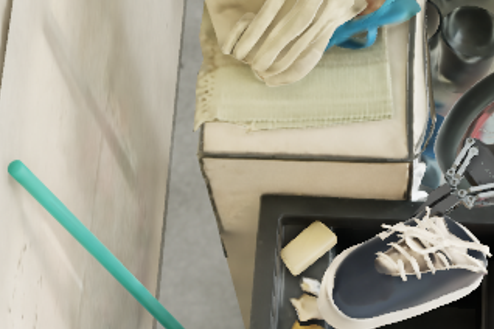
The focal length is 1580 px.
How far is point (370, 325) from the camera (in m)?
1.863
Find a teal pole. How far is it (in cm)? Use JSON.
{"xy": [128, 283], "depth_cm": 236.7}
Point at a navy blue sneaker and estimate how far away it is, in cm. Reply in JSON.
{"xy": [362, 294], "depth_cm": 184.3}
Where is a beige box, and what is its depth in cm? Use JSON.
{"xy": [400, 171], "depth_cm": 233.8}
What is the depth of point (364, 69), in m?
2.347
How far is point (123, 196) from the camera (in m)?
2.839
